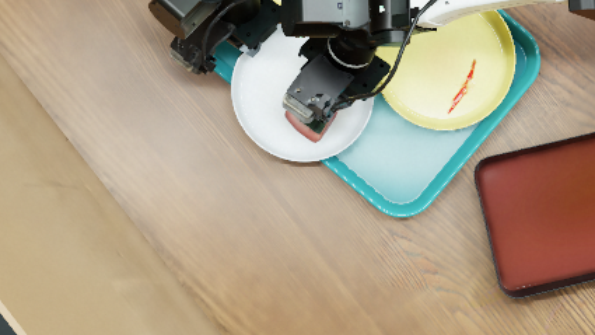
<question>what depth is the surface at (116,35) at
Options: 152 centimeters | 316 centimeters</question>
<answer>152 centimeters</answer>
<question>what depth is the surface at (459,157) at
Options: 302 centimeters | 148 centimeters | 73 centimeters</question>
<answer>148 centimeters</answer>
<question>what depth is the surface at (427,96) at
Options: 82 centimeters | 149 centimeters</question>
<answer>149 centimeters</answer>
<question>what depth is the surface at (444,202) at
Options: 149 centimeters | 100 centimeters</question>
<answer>149 centimeters</answer>
